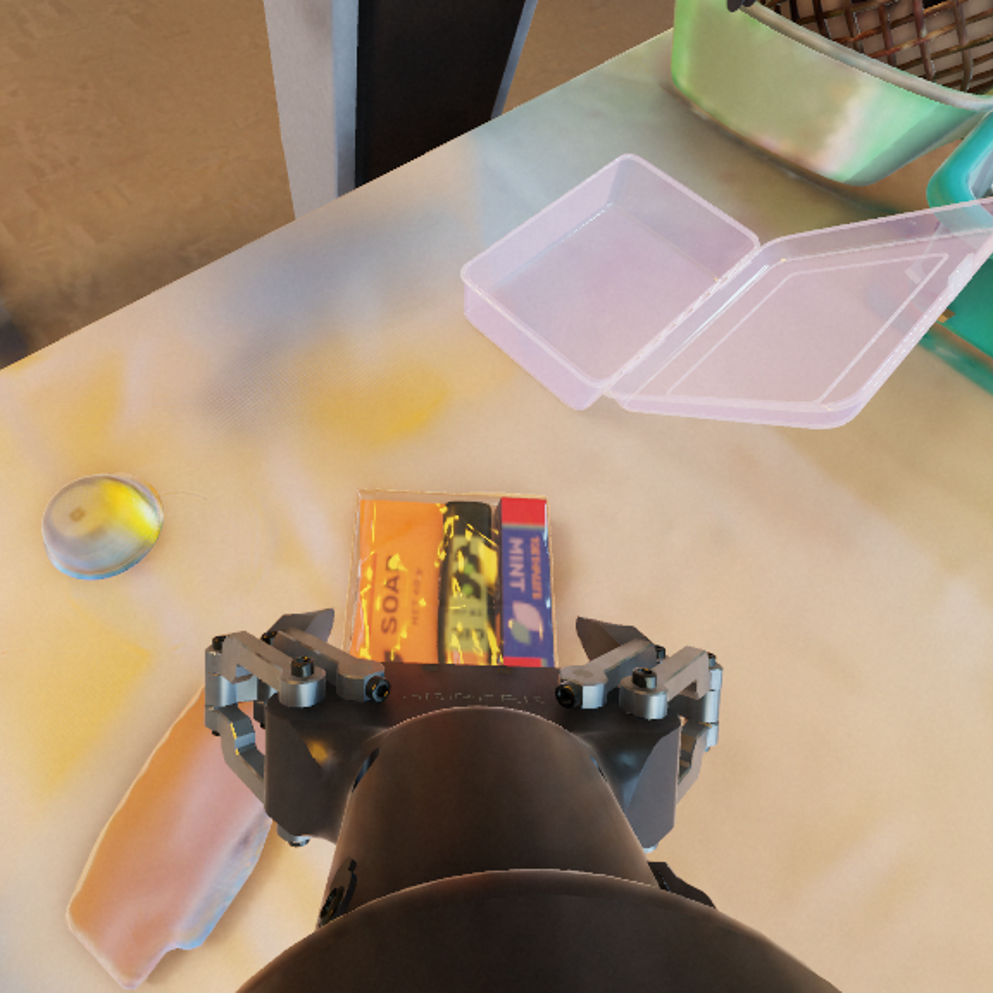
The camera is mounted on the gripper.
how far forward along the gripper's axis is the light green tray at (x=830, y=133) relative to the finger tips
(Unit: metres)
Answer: roughly 0.144 m
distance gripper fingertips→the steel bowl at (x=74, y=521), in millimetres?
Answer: roughly 180 mm
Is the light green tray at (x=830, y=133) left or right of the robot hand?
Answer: right
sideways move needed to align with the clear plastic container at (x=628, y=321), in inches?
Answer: 4.5 in right
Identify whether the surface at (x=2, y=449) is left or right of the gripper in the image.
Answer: left
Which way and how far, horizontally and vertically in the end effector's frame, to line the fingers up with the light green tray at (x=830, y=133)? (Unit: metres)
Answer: 0.267 m right, then 0.296 m up
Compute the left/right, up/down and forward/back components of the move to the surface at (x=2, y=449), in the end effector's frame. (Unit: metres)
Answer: 0.238 m left, then 0.074 m up, then 0.045 m forward
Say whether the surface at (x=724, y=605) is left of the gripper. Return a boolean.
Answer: false
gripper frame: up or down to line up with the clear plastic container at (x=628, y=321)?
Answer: up
